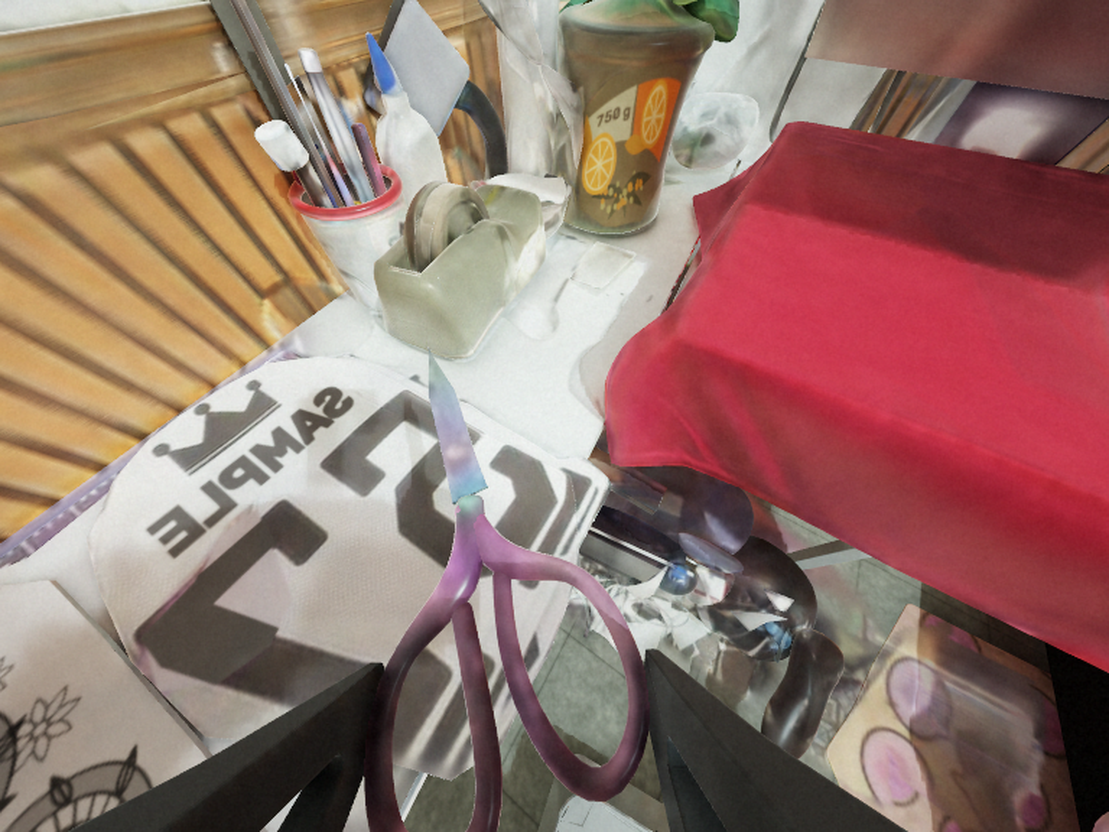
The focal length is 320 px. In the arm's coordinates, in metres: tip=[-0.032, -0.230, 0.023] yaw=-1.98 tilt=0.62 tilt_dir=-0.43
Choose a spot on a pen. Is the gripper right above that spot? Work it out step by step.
Pen: pixel (276, 80)
Spot straight below the gripper: (533, 645)
Error right in the image ≈ -0.170 m
Error up in the image ≈ 0.300 m
Image right, in the arm's axes = (cos(yaw), sin(yaw)) = (cos(-1.98), sin(-1.98)) = (-0.398, -0.917)
Image up, in the arm's axes = (-sin(yaw), cos(yaw)) = (0.917, -0.398)
Move = error right × image right + error up × image up = -0.170 × (-0.398, -0.917) + 0.300 × (0.917, -0.398) = (0.343, 0.036) m
Target = tip + move = (-0.032, -0.230) + (0.343, 0.036) = (0.311, -0.194) m
Distance to move = √(0.343² + 0.036²) = 0.345 m
Lined up (within 0.02 m)? 0.345 ≥ 0.02, so no
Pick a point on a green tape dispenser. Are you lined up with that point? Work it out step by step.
Green tape dispenser: pixel (501, 252)
Spot straight below the gripper: (533, 645)
Error right in the image ≈ -0.038 m
Error up in the image ≈ 0.290 m
Image right, in the arm's axes = (cos(yaw), sin(yaw)) = (cos(-1.98), sin(-1.98)) = (-0.398, -0.917)
Image up, in the arm's axes = (-sin(yaw), cos(yaw)) = (0.917, -0.398)
Move = error right × image right + error up × image up = -0.038 × (-0.398, -0.917) + 0.290 × (0.917, -0.398) = (0.281, -0.081) m
Target = tip + move = (-0.032, -0.230) + (0.281, -0.081) = (0.249, -0.311) m
Distance to move = √(0.281² + (-0.081)²) = 0.292 m
Lined up (within 0.02 m)? 0.292 ≥ 0.02, so no
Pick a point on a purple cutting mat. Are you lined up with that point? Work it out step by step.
Purple cutting mat: pixel (61, 519)
Spot straight below the gripper: (533, 645)
Error right in the image ≈ -0.315 m
Error up in the image ≈ 0.066 m
Image right, in the arm's axes = (cos(yaw), sin(yaw)) = (cos(-1.98), sin(-1.98)) = (-0.398, -0.917)
Image up, in the arm's axes = (-sin(yaw), cos(yaw)) = (0.917, -0.398)
Move = error right × image right + error up × image up = -0.315 × (-0.398, -0.917) + 0.066 × (0.917, -0.398) = (0.186, 0.263) m
Target = tip + move = (-0.032, -0.230) + (0.186, 0.263) = (0.154, 0.033) m
Distance to move = √(0.186² + 0.263²) = 0.322 m
Lined up (within 0.02 m)? 0.322 ≥ 0.02, so no
